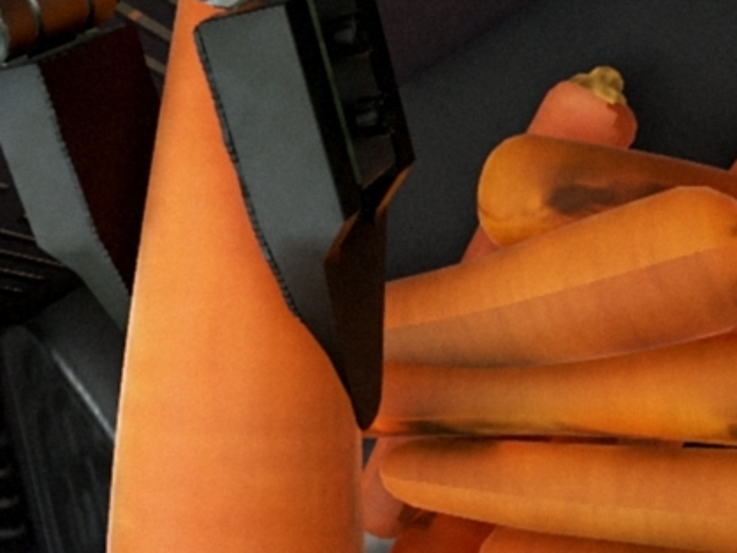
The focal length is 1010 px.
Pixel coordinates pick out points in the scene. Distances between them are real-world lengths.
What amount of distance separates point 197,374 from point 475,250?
0.858 feet

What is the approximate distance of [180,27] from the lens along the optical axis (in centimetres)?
13.9

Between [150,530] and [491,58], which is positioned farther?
[491,58]

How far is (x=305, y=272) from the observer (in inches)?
4.85

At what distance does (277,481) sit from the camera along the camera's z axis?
125 millimetres

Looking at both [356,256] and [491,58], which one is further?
[491,58]

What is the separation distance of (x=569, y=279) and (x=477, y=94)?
144 millimetres

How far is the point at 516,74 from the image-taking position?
16.25 inches

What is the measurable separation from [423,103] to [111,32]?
0.299 metres

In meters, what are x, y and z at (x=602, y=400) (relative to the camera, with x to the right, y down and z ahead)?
(0.069, 0.037, 0.319)

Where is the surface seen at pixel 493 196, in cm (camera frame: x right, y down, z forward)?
(4.0, -2.7, 33.5)

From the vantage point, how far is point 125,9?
14.17 inches

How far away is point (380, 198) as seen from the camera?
0.130 metres

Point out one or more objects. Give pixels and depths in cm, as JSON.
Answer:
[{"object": "orange carrot", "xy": [537, 284], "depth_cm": 30.4}]

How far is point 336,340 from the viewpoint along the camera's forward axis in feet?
0.422

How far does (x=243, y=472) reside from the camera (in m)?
0.124
